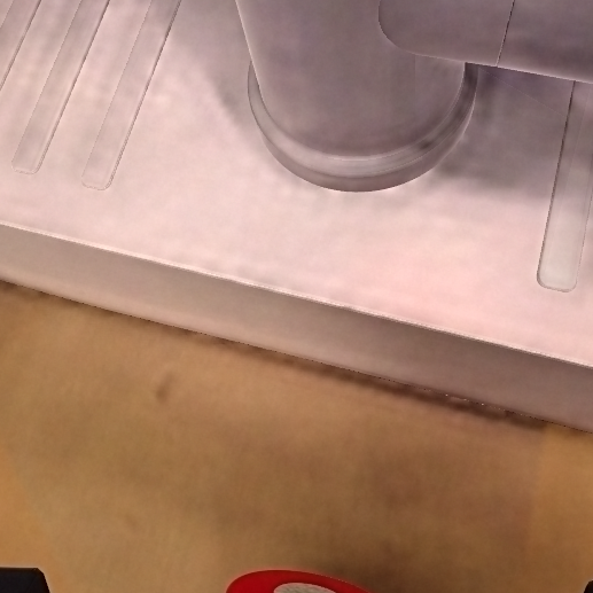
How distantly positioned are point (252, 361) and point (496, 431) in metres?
0.090

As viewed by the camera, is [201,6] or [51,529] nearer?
[201,6]

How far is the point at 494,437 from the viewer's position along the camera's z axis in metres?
0.194

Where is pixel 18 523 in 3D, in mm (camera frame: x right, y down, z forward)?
(-106, 86, 217)

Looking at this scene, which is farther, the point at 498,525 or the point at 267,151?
the point at 498,525

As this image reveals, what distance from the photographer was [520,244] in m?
0.114

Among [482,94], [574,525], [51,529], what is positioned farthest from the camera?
[51,529]

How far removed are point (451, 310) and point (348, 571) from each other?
118 mm

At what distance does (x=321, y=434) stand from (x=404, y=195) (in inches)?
4.31

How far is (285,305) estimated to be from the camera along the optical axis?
0.134 metres

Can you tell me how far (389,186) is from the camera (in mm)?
120

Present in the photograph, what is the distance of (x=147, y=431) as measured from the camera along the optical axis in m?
0.217

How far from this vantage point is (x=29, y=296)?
0.239 m

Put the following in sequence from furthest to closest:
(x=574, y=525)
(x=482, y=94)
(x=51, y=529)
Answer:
(x=51, y=529)
(x=574, y=525)
(x=482, y=94)

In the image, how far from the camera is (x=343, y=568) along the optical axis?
0.622 feet

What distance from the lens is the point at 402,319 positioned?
0.113m

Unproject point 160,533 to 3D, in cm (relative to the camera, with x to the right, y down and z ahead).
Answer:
(-4.9, 8.5, 20.5)

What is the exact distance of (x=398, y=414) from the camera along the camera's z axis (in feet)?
0.657

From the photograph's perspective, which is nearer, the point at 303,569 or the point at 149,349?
the point at 303,569

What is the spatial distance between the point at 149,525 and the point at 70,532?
32mm

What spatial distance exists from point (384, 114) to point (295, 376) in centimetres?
12.6

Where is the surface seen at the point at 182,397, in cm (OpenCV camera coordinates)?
(-4.3, 3.9, 21.8)

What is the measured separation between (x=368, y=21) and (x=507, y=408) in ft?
0.492
